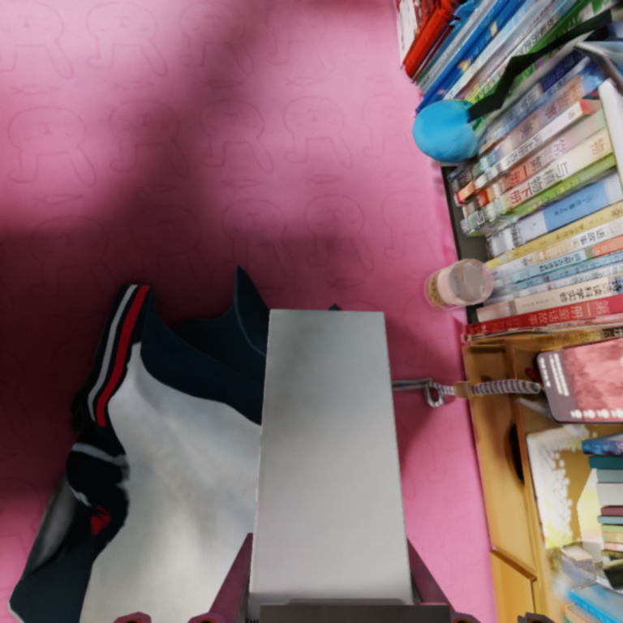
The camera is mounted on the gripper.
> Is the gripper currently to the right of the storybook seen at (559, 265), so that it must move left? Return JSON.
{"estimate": false}
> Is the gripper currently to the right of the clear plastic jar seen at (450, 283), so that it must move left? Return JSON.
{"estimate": false}
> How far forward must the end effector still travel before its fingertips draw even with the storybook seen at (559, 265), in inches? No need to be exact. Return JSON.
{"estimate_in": 9}
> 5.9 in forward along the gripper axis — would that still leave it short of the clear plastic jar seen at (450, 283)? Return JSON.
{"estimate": true}
